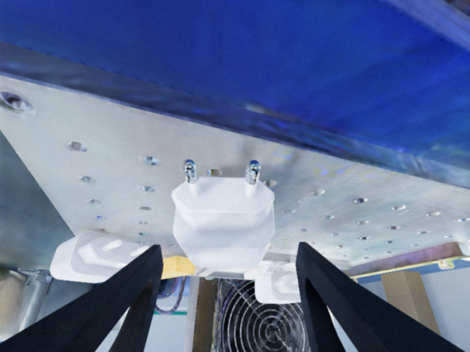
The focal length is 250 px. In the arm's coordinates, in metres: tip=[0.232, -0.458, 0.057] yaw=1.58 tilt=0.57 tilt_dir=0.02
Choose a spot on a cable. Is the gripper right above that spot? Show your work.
Cable: at (181, 288)
Spot straight below the gripper: (230, 203)
Offset right in the image ≈ -0.072 m
Offset up in the image ≈ -0.275 m
Image right, in the arm's axes = (cos(yaw), sin(yaw)) = (cos(1.58), sin(1.58)) = (-0.009, 1.000)
Image up, in the arm's axes = (-sin(yaw), cos(yaw)) = (-1.000, -0.009)
Move = offset right · image right + offset up · image up = -0.072 · (-0.009, 1.000) + (-0.275) · (-1.000, -0.009) = (0.276, -0.070) m
New position = tip + move = (0.232, -0.458) + (0.276, -0.070) = (0.508, -0.528) m
Length of the move = √(0.276² + (-0.070)²) = 0.285 m
Lined up (within 0.02 m)? 0.285 ≥ 0.02, so no
